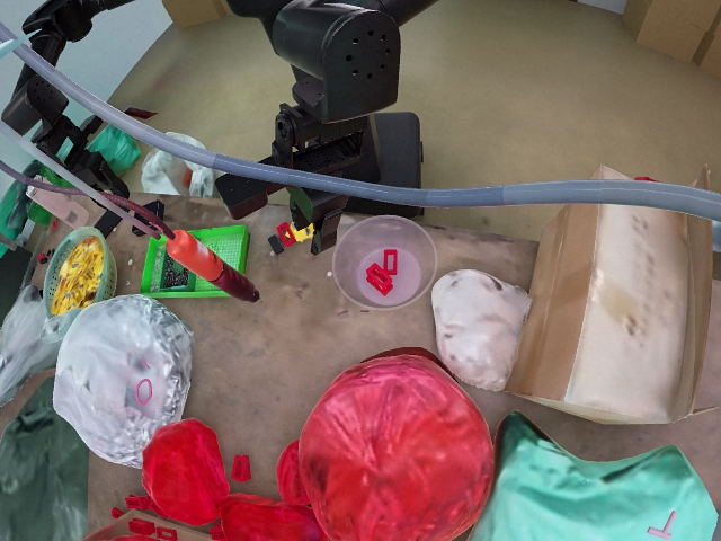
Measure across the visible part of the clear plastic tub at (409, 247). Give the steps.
Physical span ≈ 16.9 cm
Edges: (332, 263), (438, 263)
Span in the image = 438 - 332 = 106 px
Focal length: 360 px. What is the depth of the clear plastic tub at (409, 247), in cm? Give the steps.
Depth = focal length · physical span / span in the image = 360 · 16.9 / 106 = 57.4 cm
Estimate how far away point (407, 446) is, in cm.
40.2
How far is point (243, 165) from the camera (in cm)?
15.2
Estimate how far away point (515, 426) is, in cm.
43.8
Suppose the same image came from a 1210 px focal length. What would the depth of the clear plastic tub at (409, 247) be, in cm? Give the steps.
Depth = focal length · physical span / span in the image = 1210 · 16.9 / 106 = 192.9 cm
